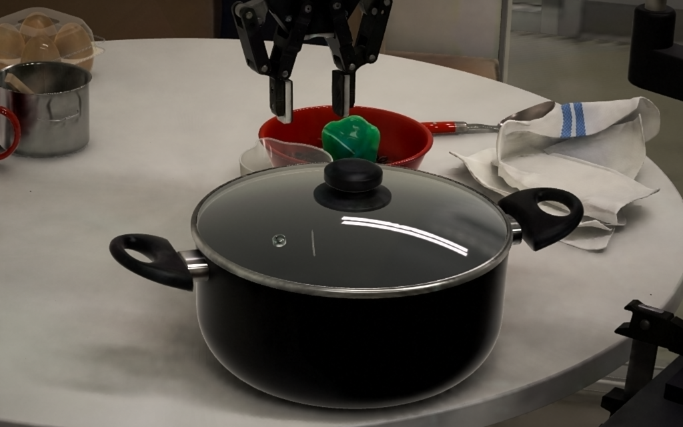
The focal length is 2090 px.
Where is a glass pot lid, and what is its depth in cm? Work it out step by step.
Pixel: (384, 221)
Opposite edges: (190, 228), (512, 228)
Span in pixels = 512 - 190 = 322 px
True span ≈ 24.8 cm
Depth = focal length * true span / span in pixels = 2090 * 24.8 / 322 = 161.0 cm
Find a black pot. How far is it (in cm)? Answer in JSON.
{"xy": [383, 347], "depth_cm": 153.0}
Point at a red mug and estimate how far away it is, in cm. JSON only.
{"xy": [5, 113], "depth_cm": 195.3}
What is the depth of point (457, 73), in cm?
228.6
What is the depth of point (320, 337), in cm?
152.7
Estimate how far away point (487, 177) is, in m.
1.972
